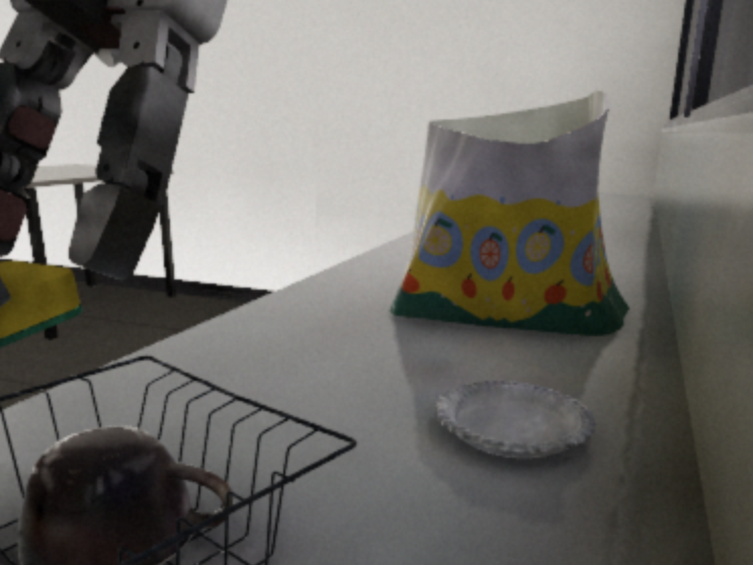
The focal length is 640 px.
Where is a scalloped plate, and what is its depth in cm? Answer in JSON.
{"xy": [503, 404], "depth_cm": 67.1}
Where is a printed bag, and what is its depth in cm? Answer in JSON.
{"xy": [476, 227], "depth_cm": 85.6}
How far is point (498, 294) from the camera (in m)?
0.898
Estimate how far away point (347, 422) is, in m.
0.632
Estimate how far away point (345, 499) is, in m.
0.504
